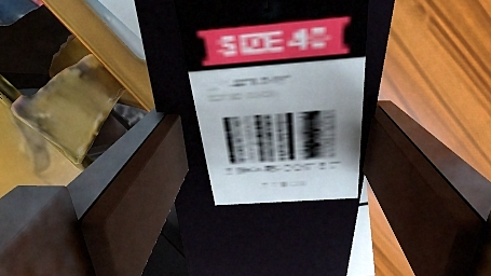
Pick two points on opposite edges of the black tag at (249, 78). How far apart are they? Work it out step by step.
Physical size: about 5.1 cm
Opposite edges: (155, 107), (388, 37)
Size in pixels = sqrt((388 - 155)^2 + (107 - 37)^2) = 243 px
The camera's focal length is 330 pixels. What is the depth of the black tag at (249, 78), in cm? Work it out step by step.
Depth = focal length * physical size / size in pixels = 330 * 5.1 / 243 = 6.9 cm
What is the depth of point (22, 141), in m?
0.226
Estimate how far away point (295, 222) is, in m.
0.092
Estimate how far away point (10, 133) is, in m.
0.225
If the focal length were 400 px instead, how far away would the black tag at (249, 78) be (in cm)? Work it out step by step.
Depth = focal length * physical size / size in pixels = 400 * 5.1 / 243 = 8.4 cm
